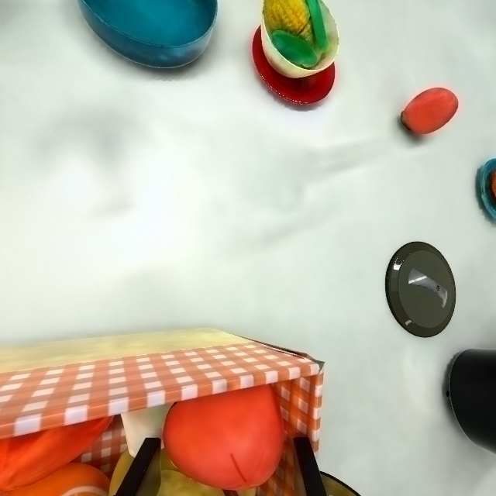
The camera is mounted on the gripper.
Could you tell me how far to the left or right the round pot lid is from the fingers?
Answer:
Right 19.0 cm.
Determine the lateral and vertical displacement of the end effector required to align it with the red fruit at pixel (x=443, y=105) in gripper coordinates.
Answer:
Right 22.5 cm / up 25.5 cm.
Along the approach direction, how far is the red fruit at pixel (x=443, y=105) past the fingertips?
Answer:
Around 16.5 cm.
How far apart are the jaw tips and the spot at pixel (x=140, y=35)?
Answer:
Around 31.6 cm.
